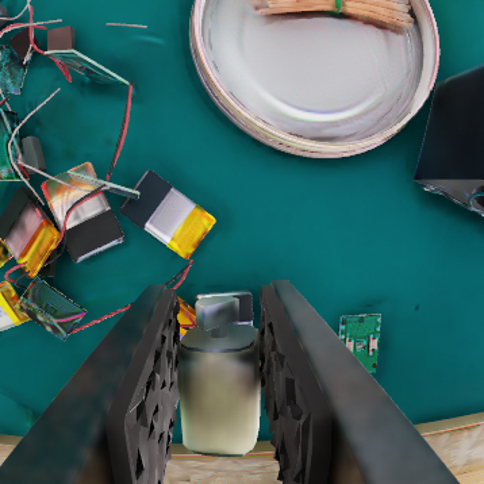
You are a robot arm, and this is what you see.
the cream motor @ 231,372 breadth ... 1.6 centimetres
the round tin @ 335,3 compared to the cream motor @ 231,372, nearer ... The cream motor
